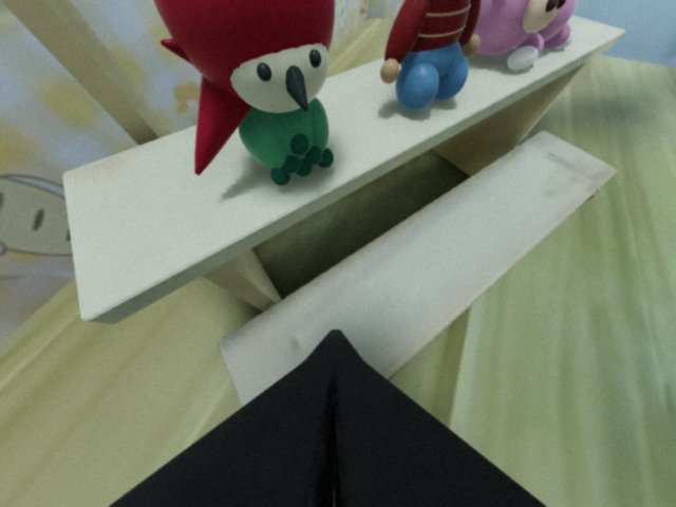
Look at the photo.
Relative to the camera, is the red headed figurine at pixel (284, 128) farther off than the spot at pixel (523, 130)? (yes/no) No
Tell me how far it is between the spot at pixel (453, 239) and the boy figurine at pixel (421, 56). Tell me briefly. Somewhere around 92 millimetres.
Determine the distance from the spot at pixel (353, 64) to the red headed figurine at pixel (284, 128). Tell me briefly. 400 millimetres
